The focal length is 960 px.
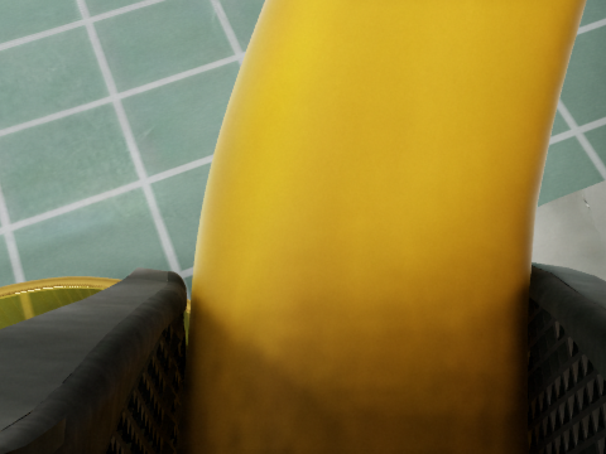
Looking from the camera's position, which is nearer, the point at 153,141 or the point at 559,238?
the point at 559,238

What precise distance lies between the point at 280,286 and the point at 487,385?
0.063 ft

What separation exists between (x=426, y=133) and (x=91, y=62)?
0.29 meters

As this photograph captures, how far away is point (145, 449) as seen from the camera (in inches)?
3.19

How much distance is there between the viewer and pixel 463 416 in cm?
7.8

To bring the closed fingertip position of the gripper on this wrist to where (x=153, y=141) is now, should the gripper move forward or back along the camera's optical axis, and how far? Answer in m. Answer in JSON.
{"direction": "forward", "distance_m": 0.229}

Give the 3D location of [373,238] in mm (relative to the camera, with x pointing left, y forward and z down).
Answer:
(-6, 80, 1)

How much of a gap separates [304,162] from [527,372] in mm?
27

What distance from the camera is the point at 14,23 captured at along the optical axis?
0.36m

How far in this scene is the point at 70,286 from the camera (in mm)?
255

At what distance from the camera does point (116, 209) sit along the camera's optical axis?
31.7 centimetres

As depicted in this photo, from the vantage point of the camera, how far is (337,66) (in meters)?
0.09

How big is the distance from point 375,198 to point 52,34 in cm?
30.2

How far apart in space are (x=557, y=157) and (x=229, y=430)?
0.26 metres

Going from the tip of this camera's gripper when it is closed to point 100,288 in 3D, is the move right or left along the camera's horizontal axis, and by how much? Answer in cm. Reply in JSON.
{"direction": "left", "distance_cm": 5.9}

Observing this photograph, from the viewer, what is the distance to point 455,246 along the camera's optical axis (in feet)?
0.26

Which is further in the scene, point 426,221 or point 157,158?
point 157,158

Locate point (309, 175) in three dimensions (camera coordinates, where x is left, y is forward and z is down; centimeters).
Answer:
(-0.1, 8.2, -0.4)

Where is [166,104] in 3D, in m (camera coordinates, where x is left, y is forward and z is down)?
(0.048, 0.338, -0.043)

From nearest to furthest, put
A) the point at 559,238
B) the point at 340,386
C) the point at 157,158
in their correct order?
the point at 340,386 < the point at 559,238 < the point at 157,158

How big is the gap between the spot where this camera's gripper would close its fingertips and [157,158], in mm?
235

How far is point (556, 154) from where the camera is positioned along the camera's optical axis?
31.7 cm

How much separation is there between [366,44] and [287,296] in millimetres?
24

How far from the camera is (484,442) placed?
0.08 metres

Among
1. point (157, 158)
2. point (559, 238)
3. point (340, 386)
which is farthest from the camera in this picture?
point (157, 158)

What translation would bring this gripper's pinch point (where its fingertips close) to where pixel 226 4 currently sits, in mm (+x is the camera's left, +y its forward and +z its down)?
(34, 260, -97)
